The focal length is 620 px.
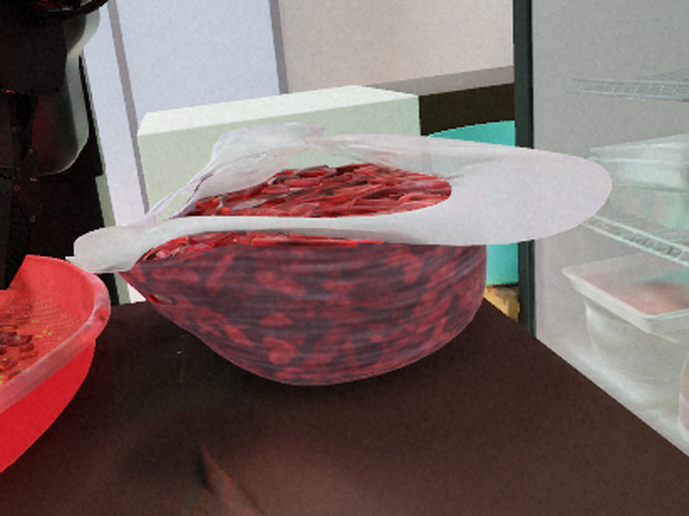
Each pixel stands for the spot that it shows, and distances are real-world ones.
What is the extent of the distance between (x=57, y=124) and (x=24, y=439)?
43.4cm

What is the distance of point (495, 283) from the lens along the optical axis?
1545mm

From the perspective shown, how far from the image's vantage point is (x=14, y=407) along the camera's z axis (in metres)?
0.405

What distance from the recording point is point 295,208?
57.3 cm

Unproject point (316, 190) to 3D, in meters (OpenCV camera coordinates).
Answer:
(-0.030, -0.070, 0.627)

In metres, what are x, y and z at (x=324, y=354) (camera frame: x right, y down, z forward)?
(-0.016, 0.072, 0.475)

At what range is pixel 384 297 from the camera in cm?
46.9

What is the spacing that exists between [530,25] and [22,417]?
1.149 metres

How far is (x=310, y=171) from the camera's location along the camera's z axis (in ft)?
2.178

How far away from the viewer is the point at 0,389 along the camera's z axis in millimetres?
386

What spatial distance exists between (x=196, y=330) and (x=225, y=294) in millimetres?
63

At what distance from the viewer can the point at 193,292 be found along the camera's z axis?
0.492m

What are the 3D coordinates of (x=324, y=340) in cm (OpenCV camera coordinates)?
(-1.6, 6.1, 47.0)

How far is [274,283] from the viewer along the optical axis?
1.523 feet

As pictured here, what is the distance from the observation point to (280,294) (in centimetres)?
46.4

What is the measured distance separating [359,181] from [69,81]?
1.326 feet

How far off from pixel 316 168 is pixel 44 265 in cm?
32.3

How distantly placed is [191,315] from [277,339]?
0.084 metres
